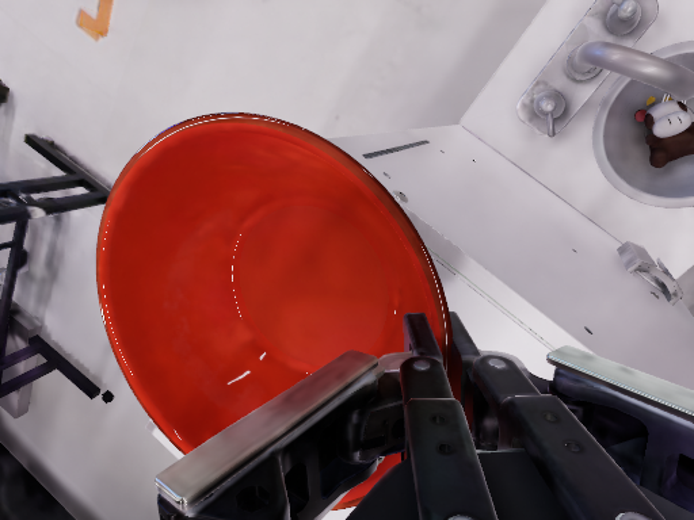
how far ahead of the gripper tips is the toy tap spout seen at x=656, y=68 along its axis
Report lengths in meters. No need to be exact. 0.22 meters
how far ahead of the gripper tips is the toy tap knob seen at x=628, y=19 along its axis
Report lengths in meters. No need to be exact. 0.32 meters
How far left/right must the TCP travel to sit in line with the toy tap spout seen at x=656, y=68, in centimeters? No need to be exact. Right 20 centimeters
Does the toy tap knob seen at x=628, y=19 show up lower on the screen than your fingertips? No
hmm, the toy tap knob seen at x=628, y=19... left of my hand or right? Right
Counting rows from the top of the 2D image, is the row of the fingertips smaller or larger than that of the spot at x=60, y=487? Smaller
